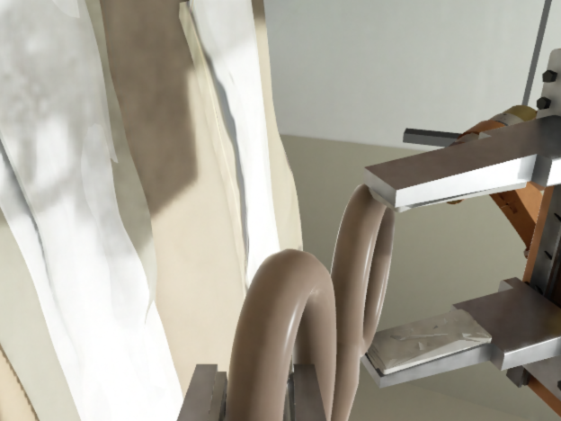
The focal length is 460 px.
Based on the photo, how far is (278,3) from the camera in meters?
1.142

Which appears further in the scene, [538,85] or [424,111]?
[424,111]

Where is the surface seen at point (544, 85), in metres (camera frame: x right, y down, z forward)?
(0.081, -0.038, 0.140)

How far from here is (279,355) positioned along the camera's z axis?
0.239 feet

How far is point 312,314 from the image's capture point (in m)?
0.091

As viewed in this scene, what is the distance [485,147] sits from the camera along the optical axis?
12.2 cm

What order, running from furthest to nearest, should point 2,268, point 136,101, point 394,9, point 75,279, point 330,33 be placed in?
1. point 330,33
2. point 394,9
3. point 136,101
4. point 75,279
5. point 2,268

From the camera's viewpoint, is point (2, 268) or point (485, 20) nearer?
point (2, 268)

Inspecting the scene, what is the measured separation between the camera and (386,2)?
1.040m

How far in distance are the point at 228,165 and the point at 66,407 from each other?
19.0 centimetres

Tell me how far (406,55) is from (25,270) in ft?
3.431

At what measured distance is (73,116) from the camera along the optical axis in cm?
21.3

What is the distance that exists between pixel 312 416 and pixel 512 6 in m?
1.086

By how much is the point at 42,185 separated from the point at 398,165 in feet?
0.518

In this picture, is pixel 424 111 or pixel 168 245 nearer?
pixel 168 245

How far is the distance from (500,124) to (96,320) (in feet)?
1.537

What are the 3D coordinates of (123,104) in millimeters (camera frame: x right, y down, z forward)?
(-86, -58, 249)

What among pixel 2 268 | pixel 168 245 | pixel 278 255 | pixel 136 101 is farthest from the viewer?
pixel 168 245

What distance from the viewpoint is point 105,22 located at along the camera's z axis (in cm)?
22.9

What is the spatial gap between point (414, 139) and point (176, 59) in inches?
37.44

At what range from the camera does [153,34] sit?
26.2cm

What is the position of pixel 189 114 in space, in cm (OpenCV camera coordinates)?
(-6.1, -6.4, 30.5)

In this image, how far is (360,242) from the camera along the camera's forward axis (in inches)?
4.53
